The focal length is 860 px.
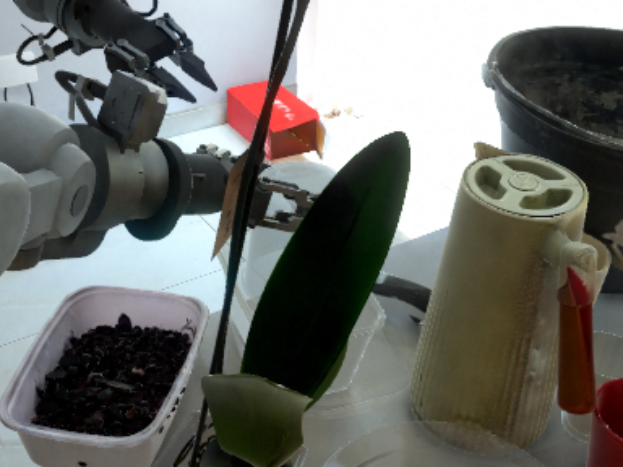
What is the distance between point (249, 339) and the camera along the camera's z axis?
0.64 metres

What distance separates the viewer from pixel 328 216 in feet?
2.08

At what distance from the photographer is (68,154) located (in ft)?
1.78

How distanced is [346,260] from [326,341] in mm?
60

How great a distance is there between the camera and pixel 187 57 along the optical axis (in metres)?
0.94

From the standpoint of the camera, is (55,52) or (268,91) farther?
(55,52)

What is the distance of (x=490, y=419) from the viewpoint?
0.77 meters

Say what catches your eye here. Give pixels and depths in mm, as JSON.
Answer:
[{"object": "pale lilac tub", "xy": [52, 339], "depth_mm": 818}, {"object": "cream thermos jug", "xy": [541, 329], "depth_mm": 723}, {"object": "potted orchid", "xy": [320, 320], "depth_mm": 631}]

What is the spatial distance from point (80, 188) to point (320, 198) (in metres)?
0.18

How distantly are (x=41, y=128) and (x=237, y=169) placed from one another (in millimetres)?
155

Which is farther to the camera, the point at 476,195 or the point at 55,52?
the point at 55,52

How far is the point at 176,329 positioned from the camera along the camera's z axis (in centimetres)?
87.5

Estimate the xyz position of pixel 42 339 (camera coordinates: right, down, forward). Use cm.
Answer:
(-25.1, 9.9, 80.2)

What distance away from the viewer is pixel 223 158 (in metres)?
0.75

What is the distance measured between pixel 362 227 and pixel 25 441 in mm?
358

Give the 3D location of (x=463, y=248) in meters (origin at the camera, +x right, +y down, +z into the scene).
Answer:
(0.125, 0.013, 0.710)

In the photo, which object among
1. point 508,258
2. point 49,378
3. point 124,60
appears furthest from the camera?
point 124,60

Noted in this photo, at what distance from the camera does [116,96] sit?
600 millimetres
